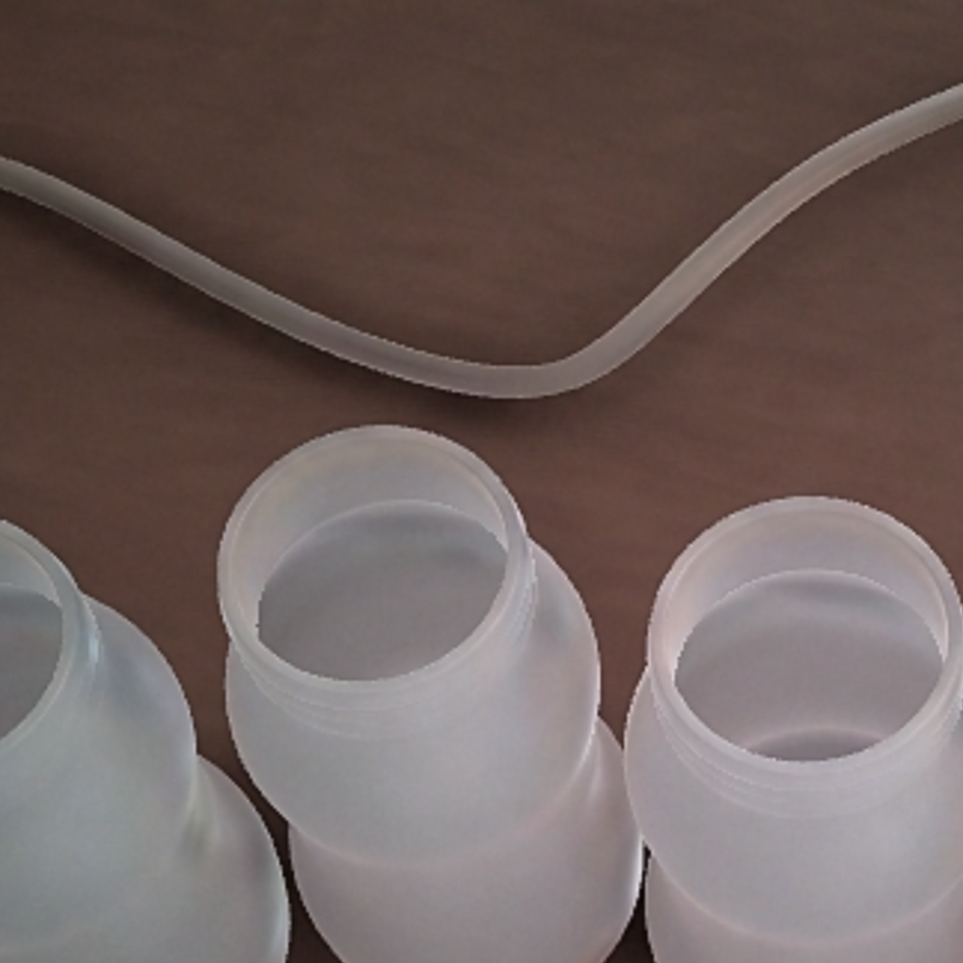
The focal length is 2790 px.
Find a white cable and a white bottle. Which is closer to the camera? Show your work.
White cable: pixel (215, 277), depth ≈ 47.4 cm
White bottle: pixel (482, 771), depth ≈ 35.2 cm
Comparison: 35.2 < 47.4
Closer to the camera: white bottle
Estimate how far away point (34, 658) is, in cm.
38.9
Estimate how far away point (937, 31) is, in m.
0.499
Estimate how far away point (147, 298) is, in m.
0.484
